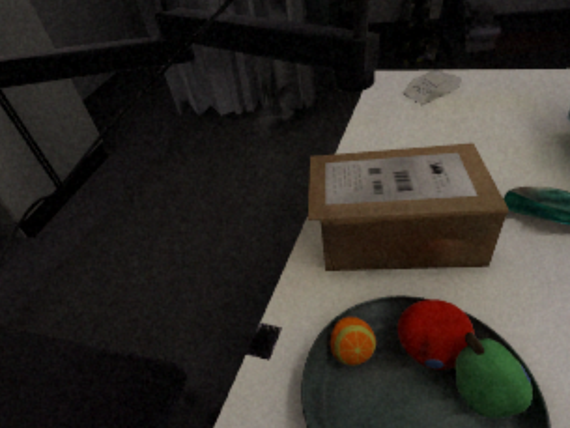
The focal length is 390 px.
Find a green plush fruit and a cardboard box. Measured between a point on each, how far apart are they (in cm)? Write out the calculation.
Green plush fruit: pixel (481, 369), depth ≈ 39.2 cm
Cardboard box: pixel (425, 232), depth ≈ 52.9 cm
Gap across the image ≈ 13.4 cm
Depth gap = 52.9 - 39.2 = 13.7 cm
Straight-line distance = sqrt(gap across the image^2 + depth gap^2) = sqrt(13.4^2 + 13.7^2) = 19.2 cm
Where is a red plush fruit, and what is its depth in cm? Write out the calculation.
Pixel: (430, 344)
Edges: (415, 360), (452, 302)
Size in pixels = sqrt((452 - 415)^2 + (360 - 302)^2) = 69 px
Real size ≈ 7.8 cm
Distance = focal length * real size / size in pixels = 390 * 7.8 / 69 = 44.1 cm
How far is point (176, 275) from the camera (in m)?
1.698
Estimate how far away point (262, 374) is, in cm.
50.4
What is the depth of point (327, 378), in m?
0.477
